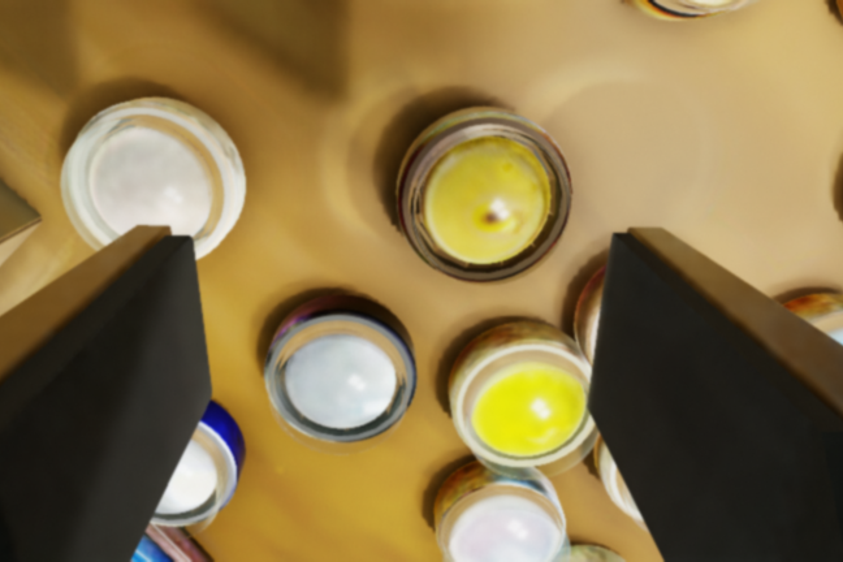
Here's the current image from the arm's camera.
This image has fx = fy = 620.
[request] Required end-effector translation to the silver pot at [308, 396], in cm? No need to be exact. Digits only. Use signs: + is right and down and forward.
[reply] -2, +5, +6
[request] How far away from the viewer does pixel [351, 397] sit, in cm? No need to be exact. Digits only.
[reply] 15
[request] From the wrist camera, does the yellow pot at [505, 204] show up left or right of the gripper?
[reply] right
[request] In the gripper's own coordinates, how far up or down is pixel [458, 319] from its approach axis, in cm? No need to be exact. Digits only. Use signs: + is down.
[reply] +4
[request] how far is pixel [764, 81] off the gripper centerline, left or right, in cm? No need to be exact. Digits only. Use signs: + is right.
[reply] +8
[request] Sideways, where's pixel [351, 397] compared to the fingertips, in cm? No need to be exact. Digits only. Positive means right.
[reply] -1
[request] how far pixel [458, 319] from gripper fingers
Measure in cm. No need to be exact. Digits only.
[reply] 8
